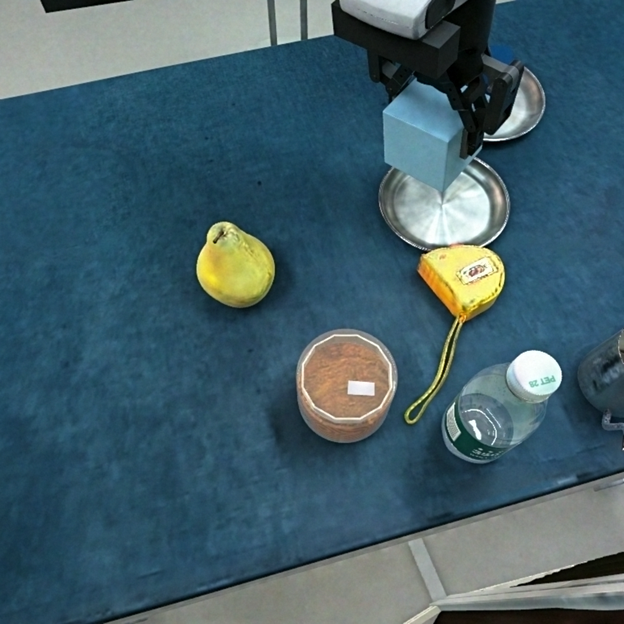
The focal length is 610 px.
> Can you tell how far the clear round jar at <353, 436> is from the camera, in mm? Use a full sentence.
In camera coordinates, the clear round jar at <353, 436> has a depth of 530mm.
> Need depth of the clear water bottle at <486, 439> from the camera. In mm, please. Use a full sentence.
The depth at the clear water bottle at <486, 439> is 462mm.
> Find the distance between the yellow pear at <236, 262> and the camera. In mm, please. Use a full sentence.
In camera coordinates, the yellow pear at <236, 262> has a depth of 559mm.
